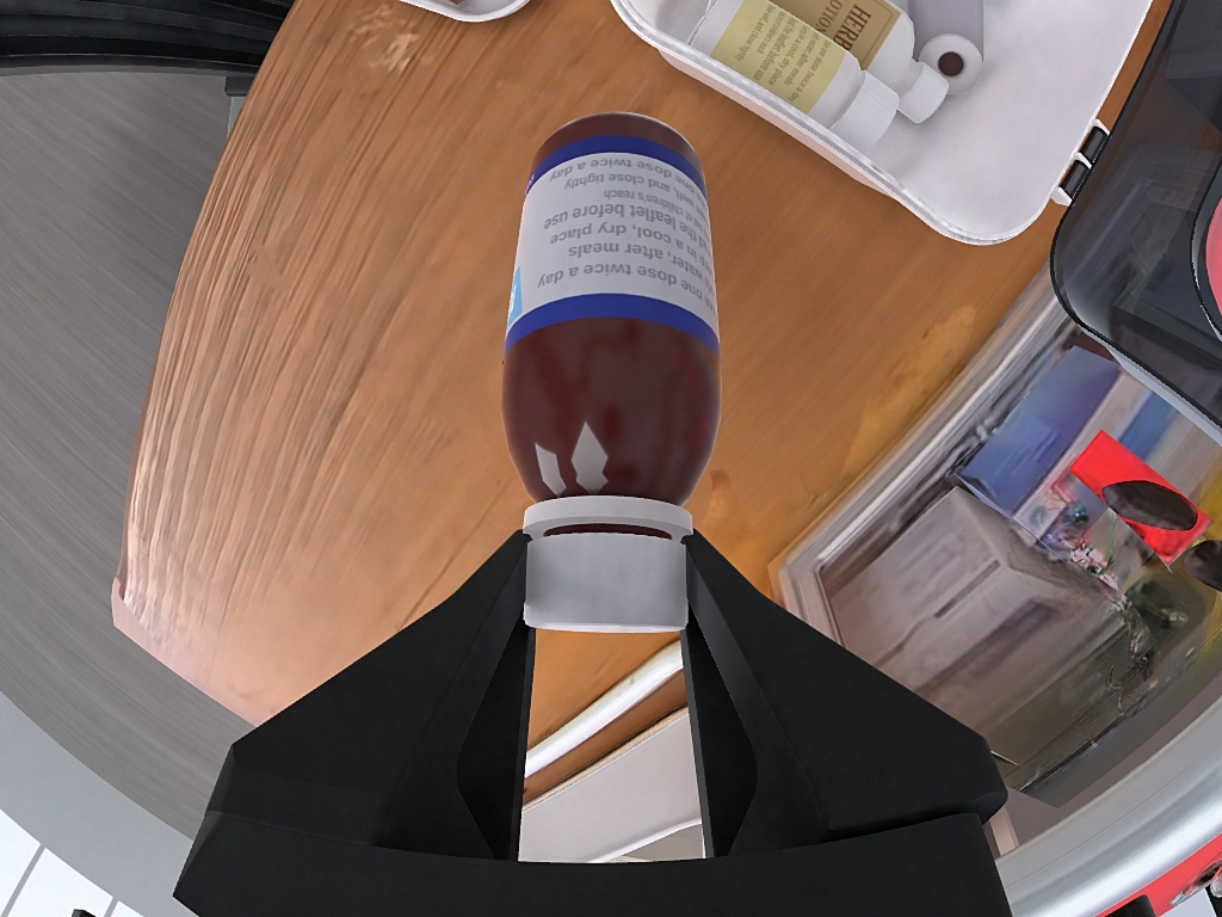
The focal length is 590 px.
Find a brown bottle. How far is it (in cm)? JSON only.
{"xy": [610, 179], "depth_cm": 11.1}
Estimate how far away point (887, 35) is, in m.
0.177
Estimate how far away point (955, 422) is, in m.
0.259
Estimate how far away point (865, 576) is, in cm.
30.1
